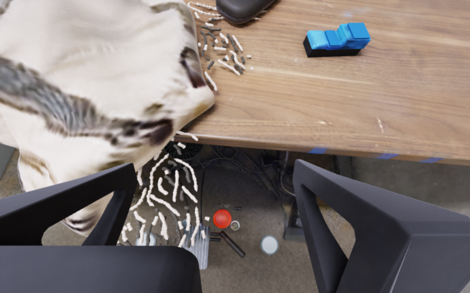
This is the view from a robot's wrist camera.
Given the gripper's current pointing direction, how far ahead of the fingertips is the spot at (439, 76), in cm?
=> 26.6 cm in the pointing direction.
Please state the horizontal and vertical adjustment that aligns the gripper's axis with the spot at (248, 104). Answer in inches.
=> You'd move 1.2 in right and 0.9 in down.
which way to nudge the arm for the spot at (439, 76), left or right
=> Looks like right.
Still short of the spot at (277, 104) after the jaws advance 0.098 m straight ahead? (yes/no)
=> Yes.
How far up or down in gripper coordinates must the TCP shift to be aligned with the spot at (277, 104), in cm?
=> You'd move 2.4 cm down.
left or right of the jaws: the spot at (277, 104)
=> Right!
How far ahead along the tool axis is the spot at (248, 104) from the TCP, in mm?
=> 184 mm more.
